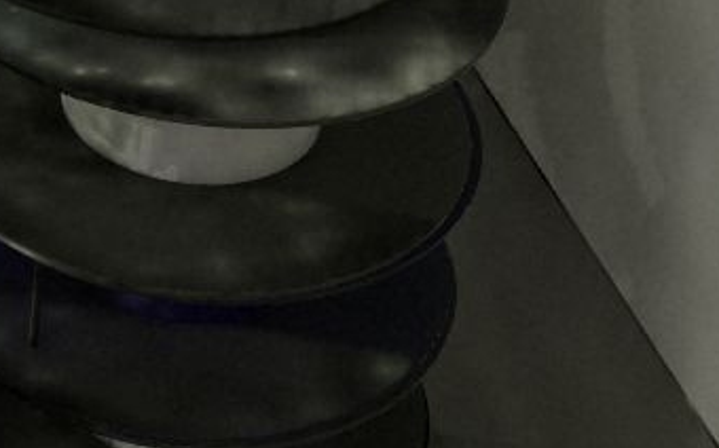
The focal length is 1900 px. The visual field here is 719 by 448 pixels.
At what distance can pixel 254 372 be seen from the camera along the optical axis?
2.268ft

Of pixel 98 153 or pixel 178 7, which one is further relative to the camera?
pixel 98 153

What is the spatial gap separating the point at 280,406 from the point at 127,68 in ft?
0.504

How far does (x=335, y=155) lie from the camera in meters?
0.685

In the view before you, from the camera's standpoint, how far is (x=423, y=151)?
69.6cm

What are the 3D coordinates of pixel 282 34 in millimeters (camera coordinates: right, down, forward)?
(-25, -61, 608)

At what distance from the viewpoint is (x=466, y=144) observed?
70.3cm

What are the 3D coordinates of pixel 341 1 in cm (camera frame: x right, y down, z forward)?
(-0.6, -7.4, 62.6)

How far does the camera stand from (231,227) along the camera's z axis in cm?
64.5

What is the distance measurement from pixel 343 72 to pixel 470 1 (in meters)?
0.068

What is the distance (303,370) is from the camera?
696mm

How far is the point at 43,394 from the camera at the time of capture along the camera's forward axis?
0.667 meters

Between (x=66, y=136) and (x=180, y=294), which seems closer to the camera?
(x=180, y=294)

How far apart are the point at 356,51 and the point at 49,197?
11.8 cm

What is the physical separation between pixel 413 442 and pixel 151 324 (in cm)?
13.8

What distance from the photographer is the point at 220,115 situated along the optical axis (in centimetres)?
57.5

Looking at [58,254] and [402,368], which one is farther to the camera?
[402,368]

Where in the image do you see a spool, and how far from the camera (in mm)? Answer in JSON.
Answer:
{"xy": [115, 178], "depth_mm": 655}
